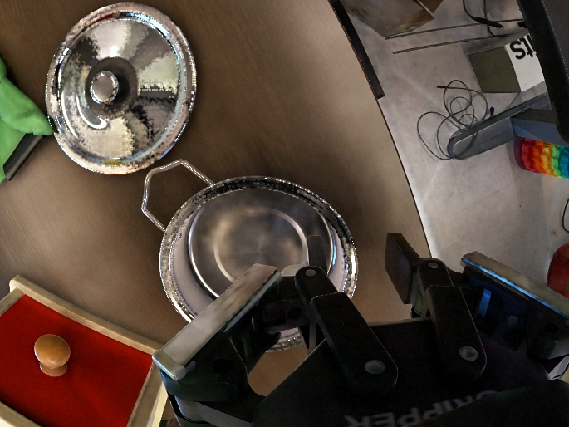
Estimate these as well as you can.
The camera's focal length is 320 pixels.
Compare the depth of the point at (198, 71) and the point at (435, 240). Which is farther? Tell me briefly.
It would be the point at (435, 240).

Say which is more distant from the camera: the metal pot lid near (124, 52) or the point at (321, 375). Tell me briefly.
It would be the metal pot lid near (124, 52).

How much further from the lens than the point at (516, 322) is the point at (41, 139)? Answer in cm. Tell me briefly.
Roughly 5.2 cm farther from the camera.

how far away is the point at (296, 267) from the camera in this shot
Answer in cm. Tell me briefly.
Depth: 13.9 cm.

distance from camera to the point at (176, 235)? Answer in cm. Tell me briefly.
Roughly 15.0 cm from the viewpoint.

If I drew a straight line from the point at (176, 235) to the metal pot lid near (124, 52), how long would it be? Answer in cm. Tell me briefly.
The distance is about 10.3 cm.

